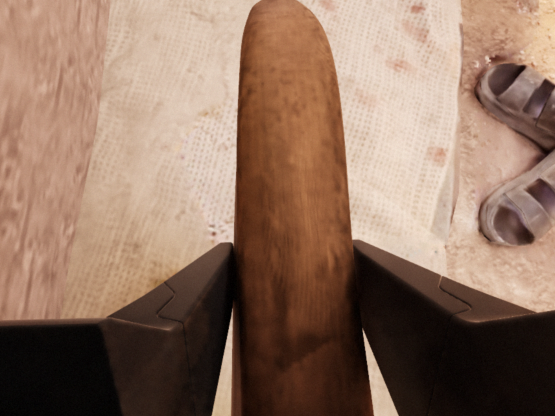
the depth at the grey sandal at (544, 186)? Round it. Don't use digits. Answer: Sixty-eight centimetres.
How far into the scene is the flat brown wooden stick at (298, 216), counting from the camera? Round it. Don't use digits. Answer: Nine centimetres.
What distance separates point (13, 217) from the camera? Round it. Don't use digits. Answer: Twenty-one centimetres.
Find the depth of point (301, 181). Round it. Don't use digits. Answer: Ten centimetres.
Taking point (202, 362) as the reference, how far behind it is point (82, 79) in depth? Round it. Don't use digits. Answer: Twenty-two centimetres.
Quick one: point (509, 213) or point (325, 336), which is farther out from the camera? Answer: Point (509, 213).
